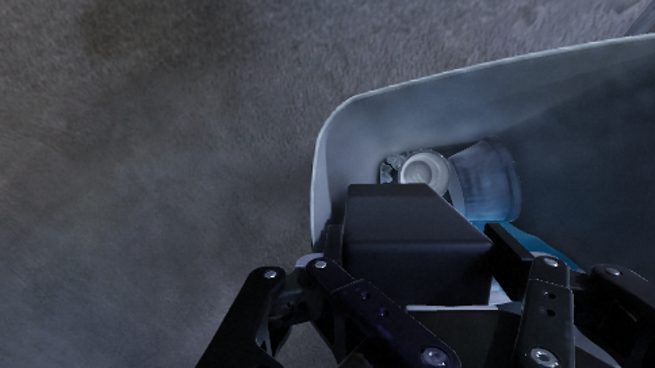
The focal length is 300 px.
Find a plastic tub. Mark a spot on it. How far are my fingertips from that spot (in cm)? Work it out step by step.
Where the fingertips would meet: pixel (411, 233), depth ≈ 17.0 cm
Plastic tub: pixel (475, 177), depth ≈ 38.4 cm
Ahead = object depth - fingertip depth = 38.4 - 17.0 = 21.4 cm
Right of the fingertips ≈ 12.6 cm
Down from the fingertips ≈ -5.2 cm
Straight-line distance = sqrt(ahead^2 + right^2 + down^2) = sqrt(21.4^2 + 12.6^2 + (-5.2)^2) = 25.4 cm
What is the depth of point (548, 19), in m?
0.438
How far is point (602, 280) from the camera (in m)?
0.106
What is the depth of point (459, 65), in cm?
45.7
